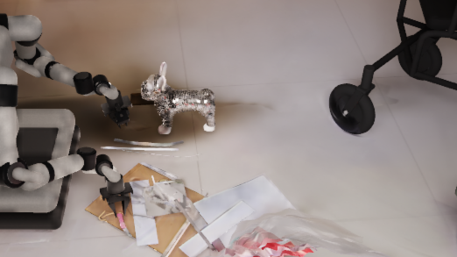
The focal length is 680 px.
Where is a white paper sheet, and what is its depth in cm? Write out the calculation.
Location: (250, 194)
Edges: (197, 211), (280, 191)
Span in pixels = sqrt((280 - 197)^2 + (211 - 191)^2) = 85 px
Physical span: about 30.8 cm
Distance = focal length * physical span / span in pixels = 680 * 30.8 / 85 = 246.4 cm
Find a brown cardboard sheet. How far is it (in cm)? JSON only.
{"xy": [165, 228], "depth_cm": 225.2}
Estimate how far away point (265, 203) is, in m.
2.345
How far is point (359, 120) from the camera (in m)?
2.565
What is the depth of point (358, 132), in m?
2.583
